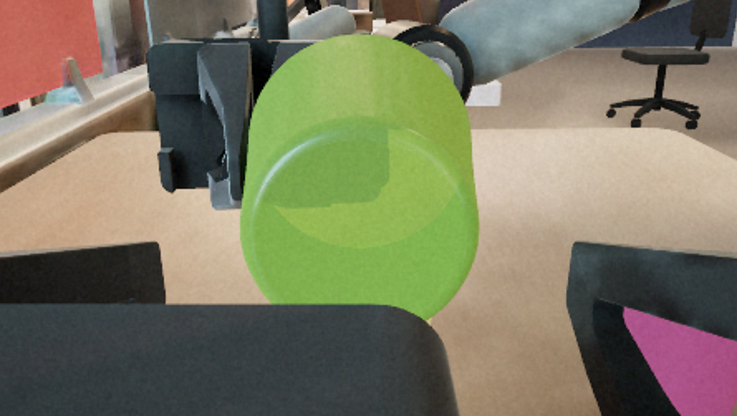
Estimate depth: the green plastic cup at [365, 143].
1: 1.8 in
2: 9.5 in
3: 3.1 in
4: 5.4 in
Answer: 4: 5.4 in
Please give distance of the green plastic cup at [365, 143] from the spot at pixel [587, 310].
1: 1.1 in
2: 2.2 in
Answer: 2: 2.2 in
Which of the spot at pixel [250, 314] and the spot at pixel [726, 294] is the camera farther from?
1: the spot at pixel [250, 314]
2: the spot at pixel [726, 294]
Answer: 2: the spot at pixel [726, 294]
